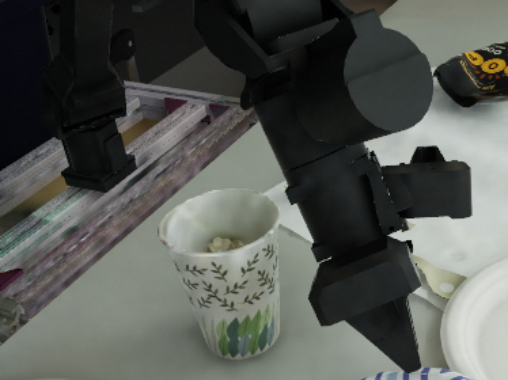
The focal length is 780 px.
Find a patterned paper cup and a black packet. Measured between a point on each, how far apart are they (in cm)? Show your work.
Patterned paper cup: pixel (220, 280), depth ≈ 55.8 cm
Black packet: pixel (507, 72), depth ≈ 93.8 cm
Difference in the image plane ≈ 36.0 cm
Depth difference = 93.8 - 55.8 = 38.0 cm
Distance = √(difference in the image plane² + depth difference²) = √(36.0² + 38.0²) = 52.3 cm
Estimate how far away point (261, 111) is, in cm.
48.7
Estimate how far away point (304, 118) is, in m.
0.450
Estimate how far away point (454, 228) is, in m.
0.740
